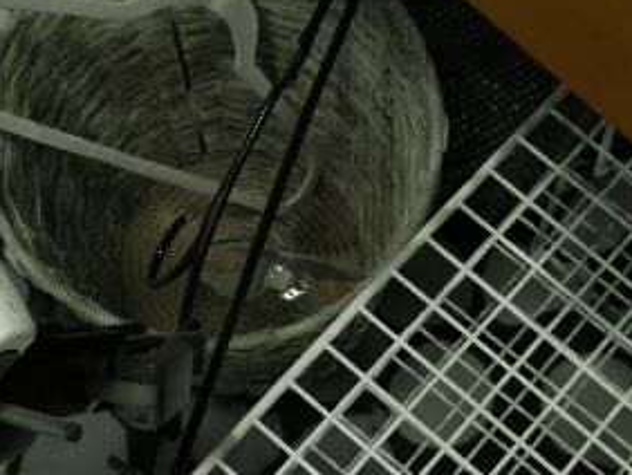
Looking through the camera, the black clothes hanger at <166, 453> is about thirty inches away.
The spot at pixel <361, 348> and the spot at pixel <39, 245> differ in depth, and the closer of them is the spot at pixel <39, 245>.
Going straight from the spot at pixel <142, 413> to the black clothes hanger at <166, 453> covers five inches.
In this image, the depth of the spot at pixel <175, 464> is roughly twenty-nine inches.
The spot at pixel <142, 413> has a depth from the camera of twenty-five inches.
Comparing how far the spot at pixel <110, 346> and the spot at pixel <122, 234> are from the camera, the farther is the spot at pixel <122, 234>.
